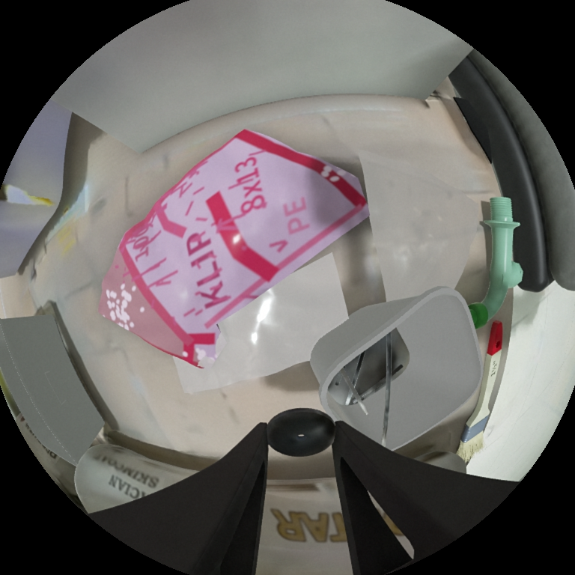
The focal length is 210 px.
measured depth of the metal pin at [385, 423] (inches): 3.7
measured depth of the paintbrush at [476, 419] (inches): 5.1
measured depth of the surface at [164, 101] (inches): 2.9
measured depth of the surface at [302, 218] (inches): 4.1
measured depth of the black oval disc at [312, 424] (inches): 2.5
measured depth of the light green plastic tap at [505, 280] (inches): 3.9
